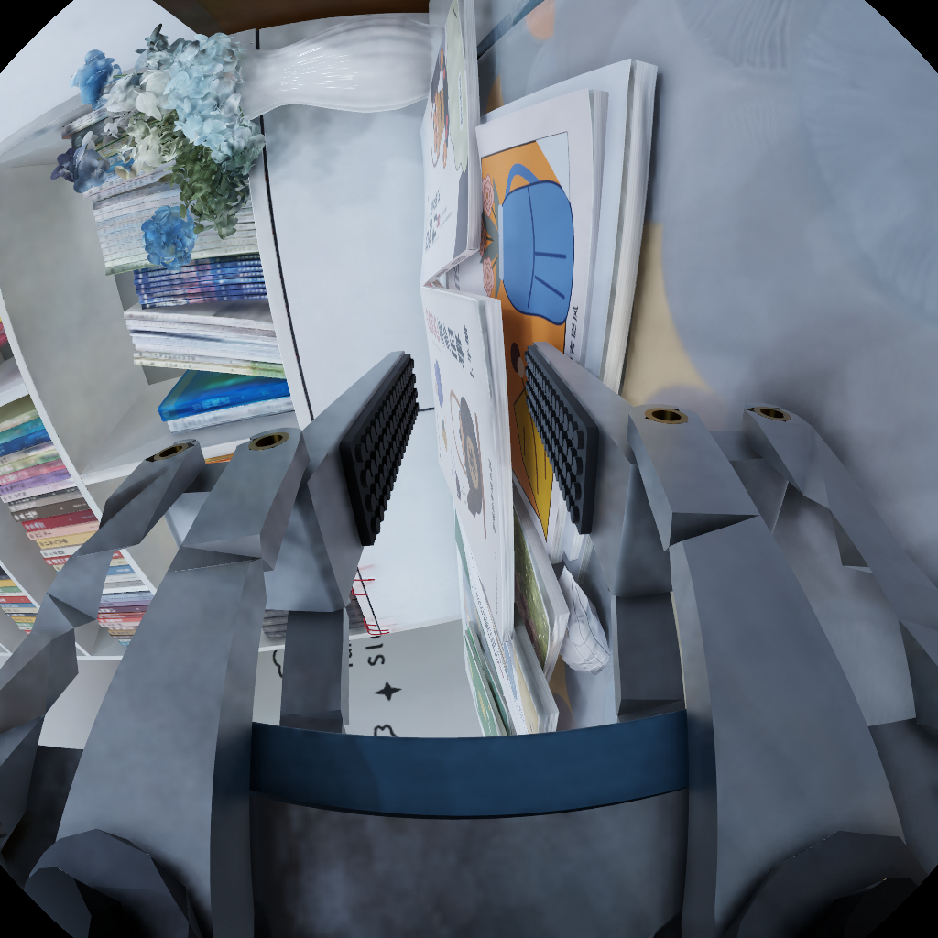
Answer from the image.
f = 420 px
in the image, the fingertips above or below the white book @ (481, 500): Above
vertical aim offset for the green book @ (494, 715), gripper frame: Down: 39cm
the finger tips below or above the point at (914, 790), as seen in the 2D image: Above
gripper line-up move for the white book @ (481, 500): Right: 1cm / down: 7cm
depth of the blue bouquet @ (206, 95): 18cm
